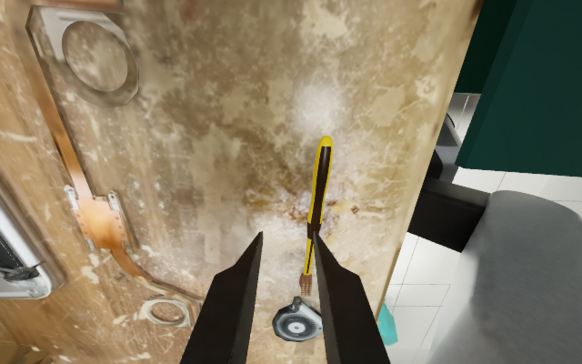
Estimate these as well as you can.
(1) How far must the jaws travel forward to reach the level of the copper heat pipe heatsink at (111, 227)?
Solution: Estimated 4.4 cm.
(2) Are my finger tips less than 28 cm off from the laptop blower fan?
Solution: yes
(3) Along the approach vector, what's the offset from the TCP to the point at (546, 242)?
Solution: 16.1 cm.
